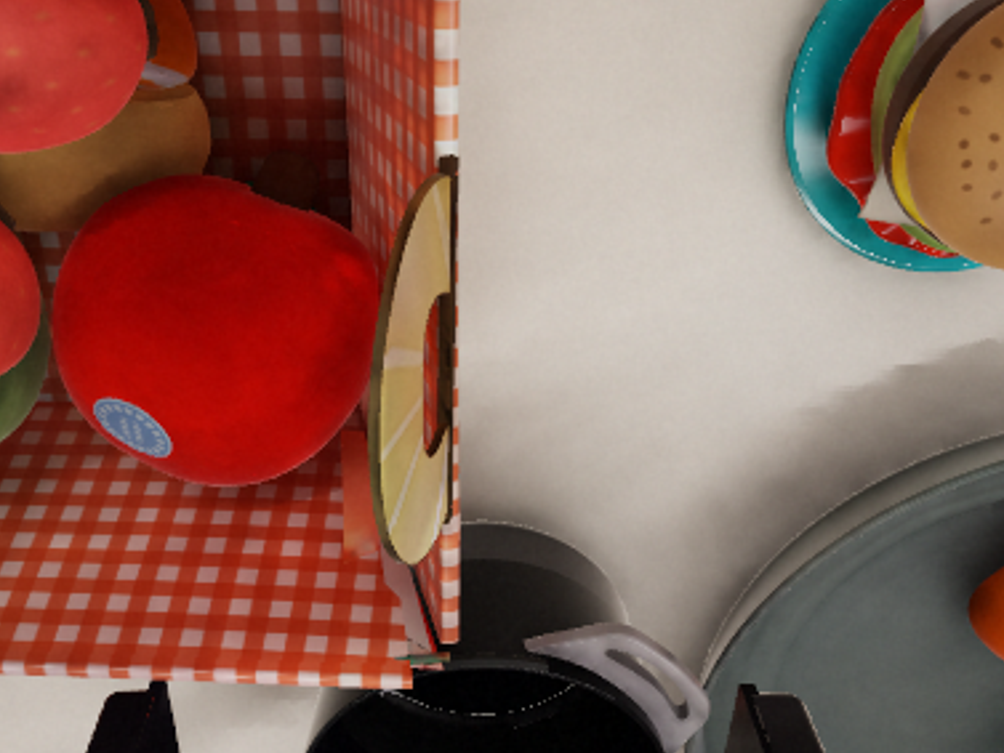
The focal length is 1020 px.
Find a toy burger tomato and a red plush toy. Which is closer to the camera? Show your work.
Toy burger tomato: at (861, 174), depth: about 26.7 cm
Red plush toy: at (187, 286), depth: about 23.1 cm
Comparison: 23.1 < 26.7
Closer: red plush toy
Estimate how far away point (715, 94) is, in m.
0.28
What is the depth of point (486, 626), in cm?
29.3
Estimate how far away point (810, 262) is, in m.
0.30
